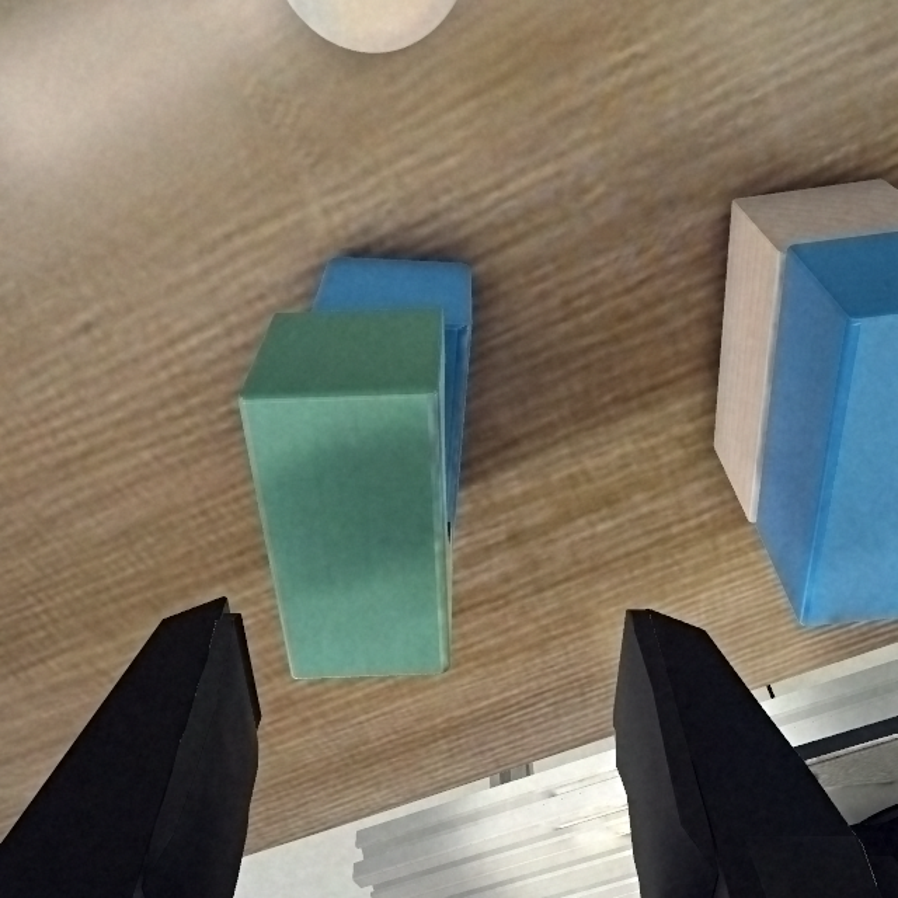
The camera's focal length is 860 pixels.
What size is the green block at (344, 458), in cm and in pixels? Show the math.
Physical span ≈ 6.7 cm
Edge pixels: (339, 310), (352, 676)
Span in the image = √((352 - 339)² + (676 - 310)²) = 366 px
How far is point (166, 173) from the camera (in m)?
0.168
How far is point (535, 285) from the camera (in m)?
0.182
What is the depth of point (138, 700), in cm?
10.1
